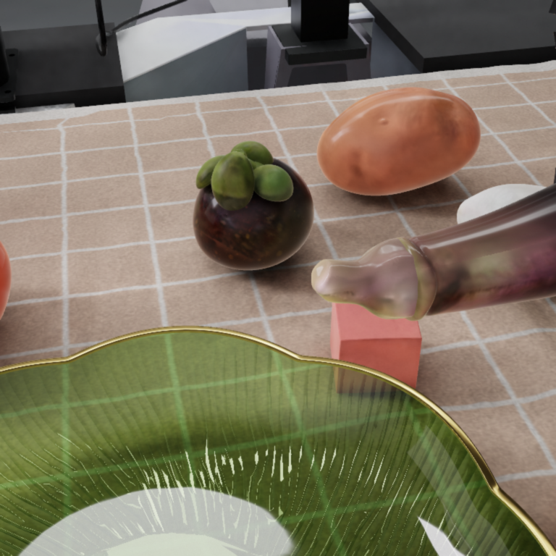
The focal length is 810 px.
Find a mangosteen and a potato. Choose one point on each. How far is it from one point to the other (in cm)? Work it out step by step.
Mangosteen: at (255, 203), depth ≈ 39.0 cm
Potato: at (400, 119), depth ≈ 44.3 cm
Difference across the image ≈ 9.4 cm
Depth difference = 44.3 - 39.0 = 5.3 cm
Straight-line distance = sqrt(difference across the image^2 + depth difference^2) = sqrt(9.4^2 + 5.3^2) = 10.8 cm
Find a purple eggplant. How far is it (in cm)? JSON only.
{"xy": [526, 236], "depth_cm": 26.0}
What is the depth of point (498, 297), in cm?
26.2
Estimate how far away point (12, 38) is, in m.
0.692
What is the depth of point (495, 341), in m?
0.379
